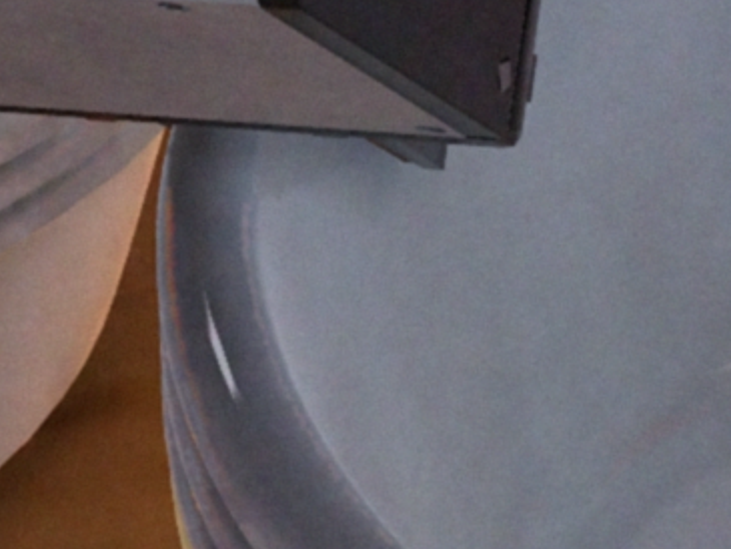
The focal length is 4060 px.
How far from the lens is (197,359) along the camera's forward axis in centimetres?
58.9

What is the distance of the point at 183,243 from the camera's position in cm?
61.0

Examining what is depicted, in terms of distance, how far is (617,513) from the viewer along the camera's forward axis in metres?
0.750

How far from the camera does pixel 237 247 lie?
0.609 m

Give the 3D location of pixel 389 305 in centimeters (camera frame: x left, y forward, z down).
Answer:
(-0.4, 69.1, 0.5)

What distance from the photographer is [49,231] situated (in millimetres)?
882

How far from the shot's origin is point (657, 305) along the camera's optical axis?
0.764 meters

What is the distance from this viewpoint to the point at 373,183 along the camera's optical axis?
0.687 metres

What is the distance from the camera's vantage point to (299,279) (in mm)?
645

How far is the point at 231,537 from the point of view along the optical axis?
57.8 centimetres

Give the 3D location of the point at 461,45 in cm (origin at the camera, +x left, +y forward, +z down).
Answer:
(-1.3, 55.6, -3.1)
